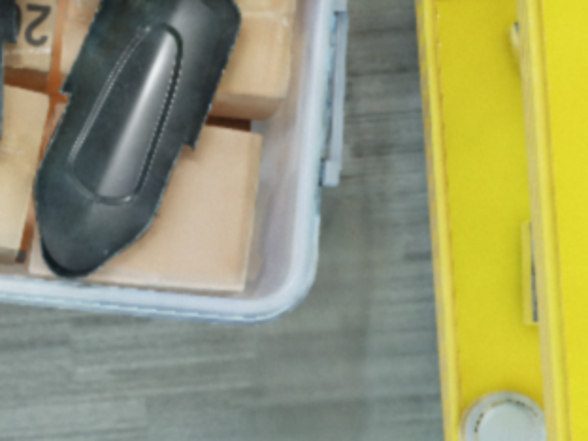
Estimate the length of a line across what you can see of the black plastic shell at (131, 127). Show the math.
True size ≈ 12.1 cm
Edges: (67, 102), (182, 148)
Size in pixels = √((182 - 67)² + (148 - 102)²) = 124 px
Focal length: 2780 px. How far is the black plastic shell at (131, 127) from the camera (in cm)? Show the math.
Depth = focal length · true size / size in pixels = 2780 · 12.1 / 124 = 271.3 cm
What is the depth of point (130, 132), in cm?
273.7
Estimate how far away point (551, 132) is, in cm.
252.5
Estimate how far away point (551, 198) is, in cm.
252.3
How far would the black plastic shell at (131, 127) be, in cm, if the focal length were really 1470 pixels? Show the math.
Depth = focal length · true size / size in pixels = 1470 · 12.1 / 124 = 143.4 cm
